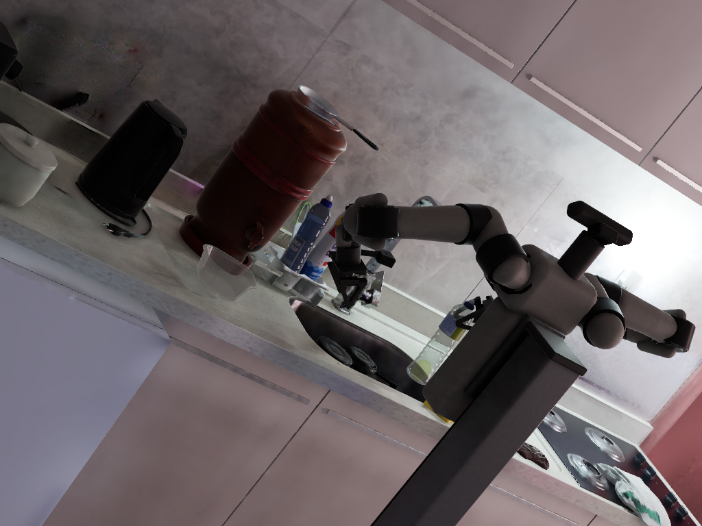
Query: quick q: the clear bottle at [423, 374] under 6m from the cam?
Result: yes
Query: How far from the camera would you say the black appliance at [131, 160] is? Give it in m. Roughly is fine. Leave out the unit.
Result: 4.1
Query: Estimate the distance between the camera and the clear dish at [221, 272]. Give it in m. Roughly is fine. Leave out the unit.
Result: 4.1
Query: What depth does the camera see point [635, 105] at? Give it in m. Roughly is fine. Leave out the unit.
Result: 4.4
